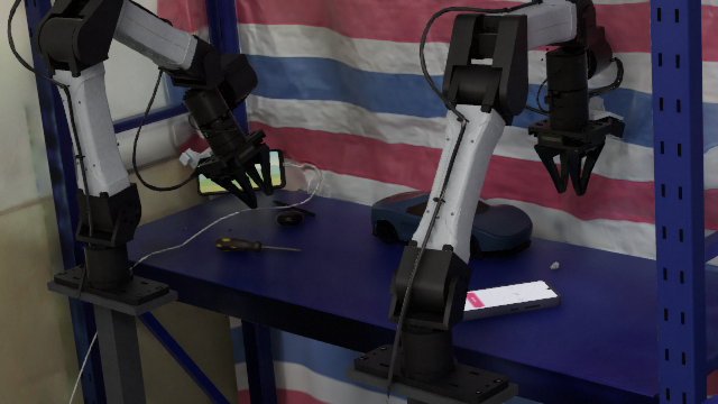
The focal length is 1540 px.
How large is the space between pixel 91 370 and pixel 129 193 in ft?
1.622

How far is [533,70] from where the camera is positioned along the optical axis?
7.672ft

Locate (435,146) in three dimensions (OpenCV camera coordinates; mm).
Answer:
(127, -92, 2539)

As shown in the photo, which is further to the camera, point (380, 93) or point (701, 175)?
point (380, 93)

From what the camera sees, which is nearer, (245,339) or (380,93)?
(380,93)

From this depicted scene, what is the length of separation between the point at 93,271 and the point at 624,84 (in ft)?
2.712

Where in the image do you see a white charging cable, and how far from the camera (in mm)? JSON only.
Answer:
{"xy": [286, 165], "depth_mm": 2783}

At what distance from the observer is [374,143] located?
8.698ft

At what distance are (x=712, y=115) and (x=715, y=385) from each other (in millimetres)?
424

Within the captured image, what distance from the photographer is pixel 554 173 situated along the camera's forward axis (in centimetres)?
218.6

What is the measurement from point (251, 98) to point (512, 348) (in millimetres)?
959

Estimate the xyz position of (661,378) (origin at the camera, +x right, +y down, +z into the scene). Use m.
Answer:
(0.355, 0.207, 1.802)

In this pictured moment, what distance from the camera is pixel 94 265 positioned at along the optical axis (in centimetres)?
225.1

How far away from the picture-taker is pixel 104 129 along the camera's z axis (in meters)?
2.213

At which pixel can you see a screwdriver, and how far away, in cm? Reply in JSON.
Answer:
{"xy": [220, 245], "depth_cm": 245.3}

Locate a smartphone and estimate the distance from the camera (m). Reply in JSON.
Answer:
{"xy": [524, 299], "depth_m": 2.116}

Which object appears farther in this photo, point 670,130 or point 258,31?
point 258,31

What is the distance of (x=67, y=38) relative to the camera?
7.000 ft

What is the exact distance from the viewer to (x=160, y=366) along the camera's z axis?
2.855 m

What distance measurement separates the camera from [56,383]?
2.680 metres
